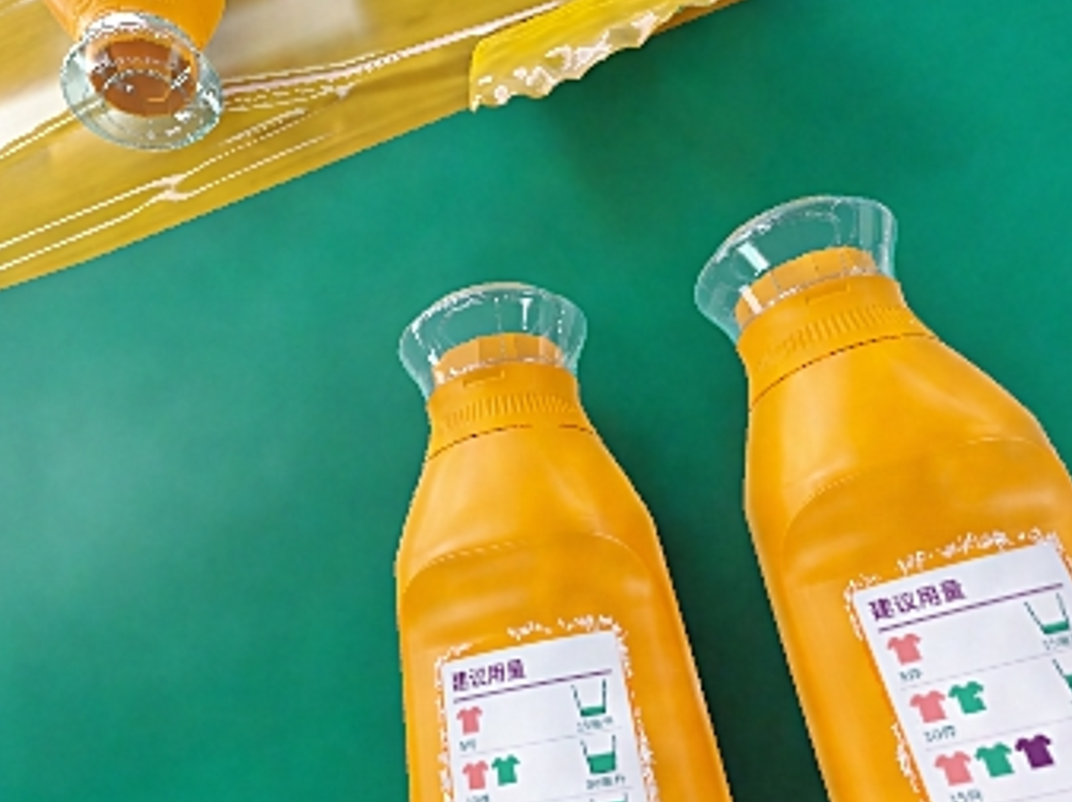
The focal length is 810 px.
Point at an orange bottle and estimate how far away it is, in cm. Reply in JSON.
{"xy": [505, 591], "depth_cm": 21.1}
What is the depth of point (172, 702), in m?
0.292
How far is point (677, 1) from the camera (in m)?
0.257
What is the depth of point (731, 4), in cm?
34.2
